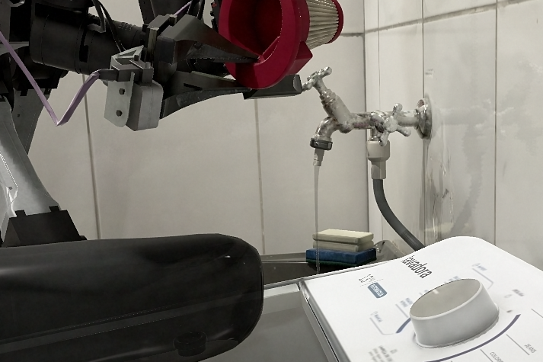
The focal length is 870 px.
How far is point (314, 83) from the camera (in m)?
1.185
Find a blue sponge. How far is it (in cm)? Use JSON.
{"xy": [329, 255], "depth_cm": 142.1}
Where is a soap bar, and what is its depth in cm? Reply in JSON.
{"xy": [365, 241], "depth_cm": 143.1}
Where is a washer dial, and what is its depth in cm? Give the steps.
Pixel: (460, 314)
Edges: (413, 328), (491, 297)
Span in the image = √((491 - 413)² + (328 - 297)²) = 84 px
Real span ≈ 5.5 cm
Depth = focal length · real span / span in the image = 870 · 5.5 / 84 = 57.0 cm
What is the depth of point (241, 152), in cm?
165.5
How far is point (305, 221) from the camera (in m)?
1.700
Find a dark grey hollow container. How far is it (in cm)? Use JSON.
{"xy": [206, 296], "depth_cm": 63.5}
